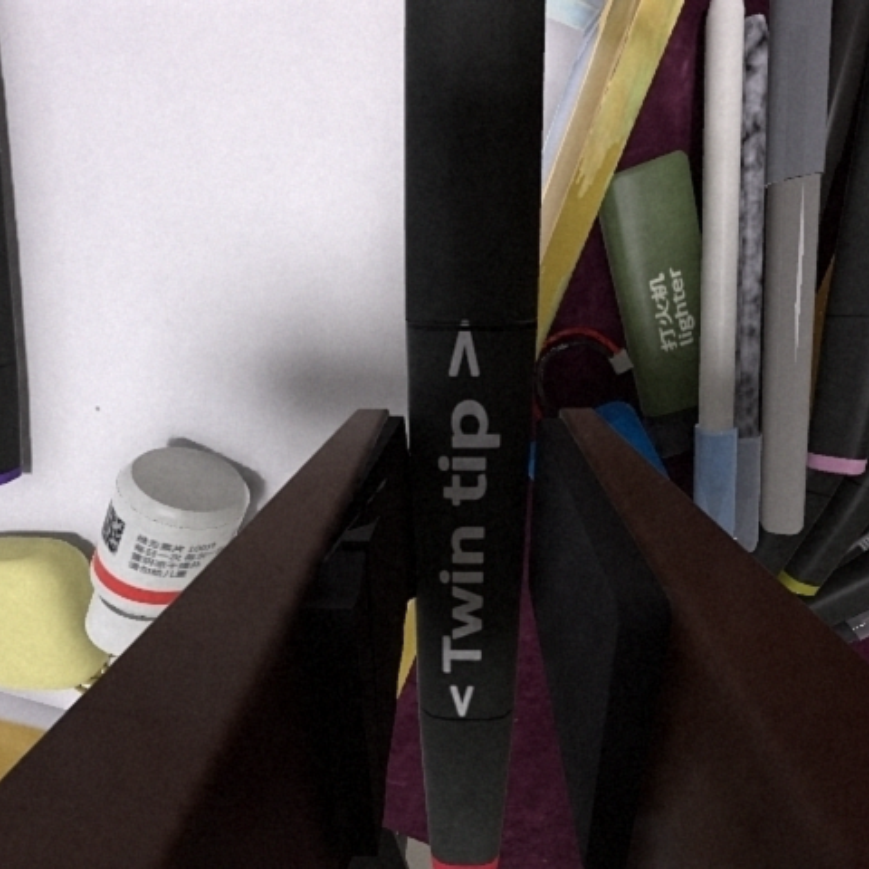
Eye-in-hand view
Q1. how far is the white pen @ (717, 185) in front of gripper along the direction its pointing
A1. Ignoring sideways offset, the white pen @ (717, 185) is ahead of the fingertips along the approach axis by 7.8 cm.

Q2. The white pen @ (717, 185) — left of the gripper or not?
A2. no

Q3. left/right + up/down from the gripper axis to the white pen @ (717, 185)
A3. The sideways and vertical offset from the gripper's axis to the white pen @ (717, 185) is 6.1 cm right and 4.8 cm up.

